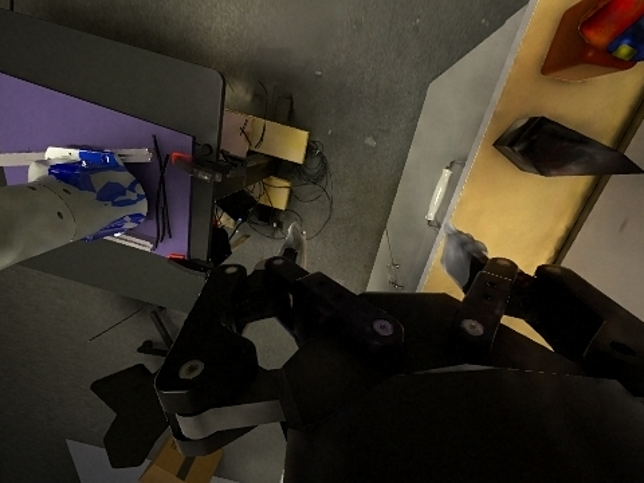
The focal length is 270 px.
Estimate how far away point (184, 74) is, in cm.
51.2
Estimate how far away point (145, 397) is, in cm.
129.1
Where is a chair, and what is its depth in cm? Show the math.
Pixel: (137, 408)
Endpoints: (123, 369), (145, 458)
Apparent size = sqrt((145 - 123)^2 + (458 - 369)^2) = 92 px
True size: about 43.3 cm
Distance from the camera = focal length * true size / apparent size = 270 * 43.3 / 92 = 127.1 cm
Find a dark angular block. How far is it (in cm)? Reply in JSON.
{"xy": [529, 142], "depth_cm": 32.7}
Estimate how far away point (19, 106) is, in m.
0.559
